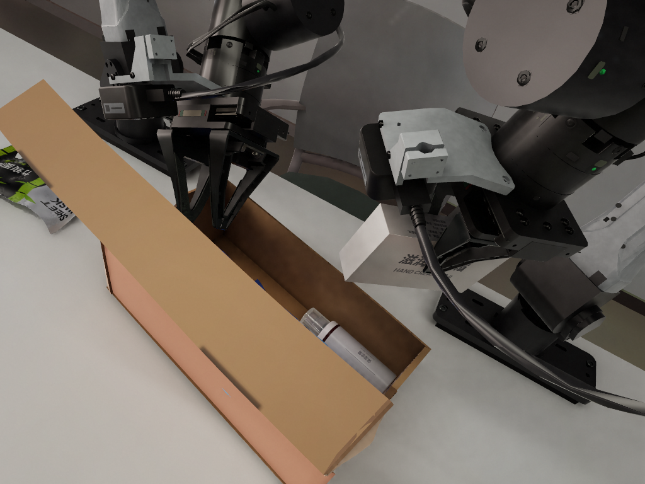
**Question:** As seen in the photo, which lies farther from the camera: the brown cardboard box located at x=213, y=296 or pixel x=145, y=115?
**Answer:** Pixel x=145, y=115

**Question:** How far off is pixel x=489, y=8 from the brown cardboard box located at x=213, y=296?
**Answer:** Approx. 6.8 in

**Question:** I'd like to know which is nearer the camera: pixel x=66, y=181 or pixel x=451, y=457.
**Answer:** Pixel x=66, y=181

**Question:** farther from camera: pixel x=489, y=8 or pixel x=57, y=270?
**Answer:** Pixel x=57, y=270

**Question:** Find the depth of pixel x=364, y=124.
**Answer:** Approx. 45.2 in

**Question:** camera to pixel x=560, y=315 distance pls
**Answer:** Approx. 16.4 in

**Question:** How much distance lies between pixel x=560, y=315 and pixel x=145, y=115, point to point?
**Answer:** Approx. 15.9 in

